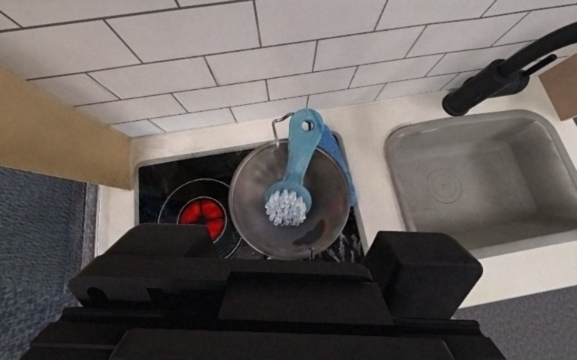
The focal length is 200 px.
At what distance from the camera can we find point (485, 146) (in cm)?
33.4

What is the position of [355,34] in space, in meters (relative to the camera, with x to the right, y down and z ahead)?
(0.059, -0.127, 0.171)

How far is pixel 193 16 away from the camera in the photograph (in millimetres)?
135

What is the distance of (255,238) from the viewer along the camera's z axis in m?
0.16

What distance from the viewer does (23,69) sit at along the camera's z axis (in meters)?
0.15

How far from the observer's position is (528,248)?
9.31 inches

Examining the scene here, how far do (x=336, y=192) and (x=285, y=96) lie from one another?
14.0 centimetres

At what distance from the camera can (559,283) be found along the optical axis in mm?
231

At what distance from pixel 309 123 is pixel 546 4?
0.24 meters

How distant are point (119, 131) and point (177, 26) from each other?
0.589 feet

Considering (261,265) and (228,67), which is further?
(228,67)

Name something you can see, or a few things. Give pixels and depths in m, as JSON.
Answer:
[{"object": "blue brush", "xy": [297, 199], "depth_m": 0.158}, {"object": "tap spout", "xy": [527, 56], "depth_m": 0.190}]

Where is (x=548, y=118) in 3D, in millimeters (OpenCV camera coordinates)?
(368, -87, 277)

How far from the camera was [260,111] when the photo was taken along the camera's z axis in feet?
0.85

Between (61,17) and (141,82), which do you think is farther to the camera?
(141,82)

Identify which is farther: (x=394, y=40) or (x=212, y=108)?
(x=212, y=108)

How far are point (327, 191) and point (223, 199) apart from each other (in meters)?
0.14

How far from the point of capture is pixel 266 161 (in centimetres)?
17.9
